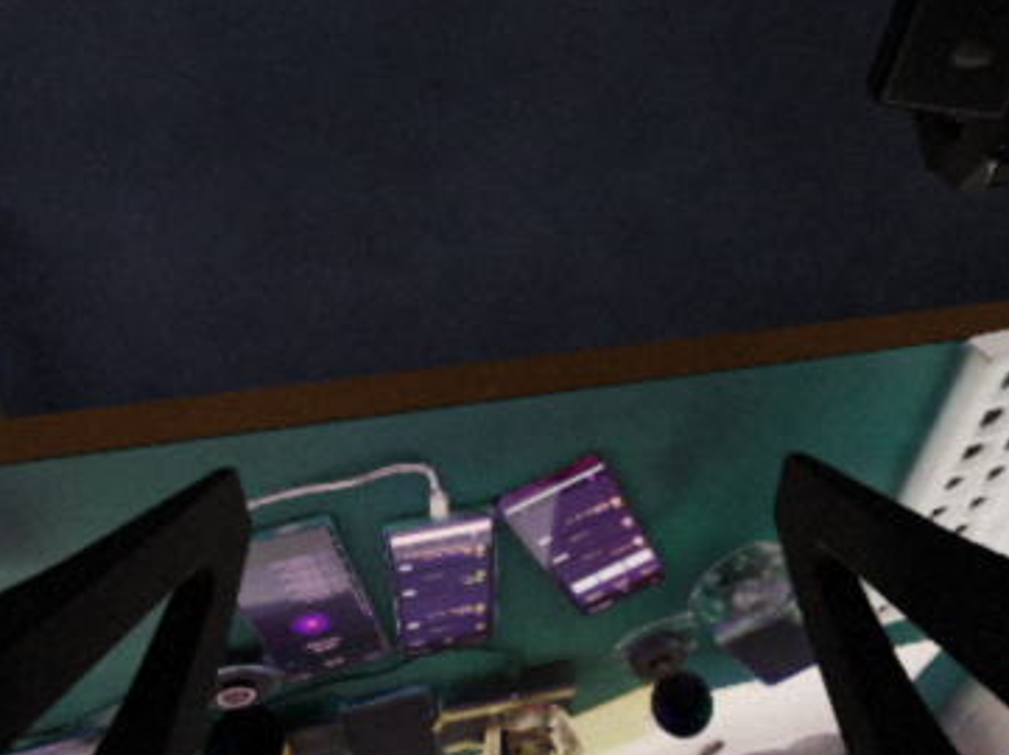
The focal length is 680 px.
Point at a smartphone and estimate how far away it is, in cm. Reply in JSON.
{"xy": [434, 599], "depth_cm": 46.8}
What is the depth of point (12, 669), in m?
0.06
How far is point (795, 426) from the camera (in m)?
0.46
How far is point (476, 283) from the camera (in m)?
1.25
